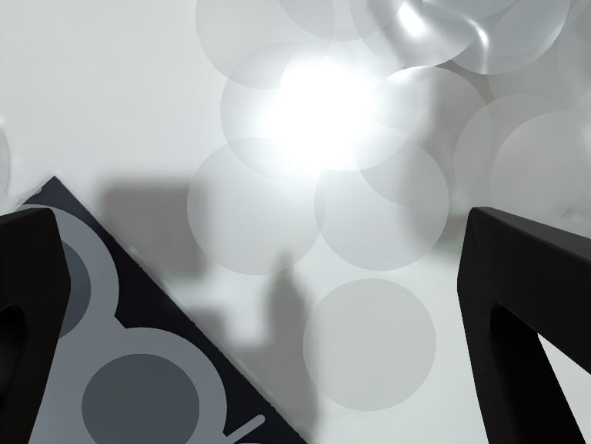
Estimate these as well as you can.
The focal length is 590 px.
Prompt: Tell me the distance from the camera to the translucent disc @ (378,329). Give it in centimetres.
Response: 27.2 centimetres

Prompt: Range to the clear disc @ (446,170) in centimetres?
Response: 26.7 centimetres

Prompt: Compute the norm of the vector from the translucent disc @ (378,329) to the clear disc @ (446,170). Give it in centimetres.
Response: 7.9 centimetres

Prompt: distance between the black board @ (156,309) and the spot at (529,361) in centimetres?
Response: 21.6 centimetres

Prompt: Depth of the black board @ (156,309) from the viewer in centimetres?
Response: 26.6 centimetres

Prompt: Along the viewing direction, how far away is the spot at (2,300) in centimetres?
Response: 6.8 centimetres

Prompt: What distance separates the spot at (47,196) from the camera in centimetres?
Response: 26.0 centimetres

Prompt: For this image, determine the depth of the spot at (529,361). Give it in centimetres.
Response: 7.2 centimetres

